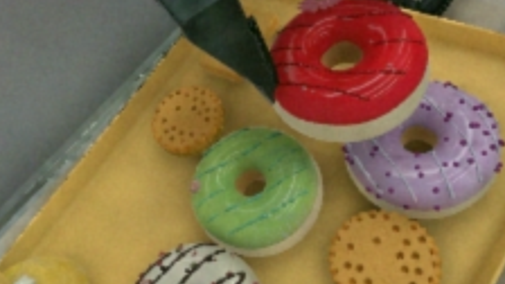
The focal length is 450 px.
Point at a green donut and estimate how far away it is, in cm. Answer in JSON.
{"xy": [289, 192], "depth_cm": 21.7}
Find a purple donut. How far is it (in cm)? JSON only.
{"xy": [404, 188], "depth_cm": 20.0}
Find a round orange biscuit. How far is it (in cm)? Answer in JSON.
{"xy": [174, 127], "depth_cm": 28.4}
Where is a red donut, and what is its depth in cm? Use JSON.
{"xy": [339, 19], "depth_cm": 19.3}
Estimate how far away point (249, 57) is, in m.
0.169
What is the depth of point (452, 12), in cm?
26.9
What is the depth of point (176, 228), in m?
0.261
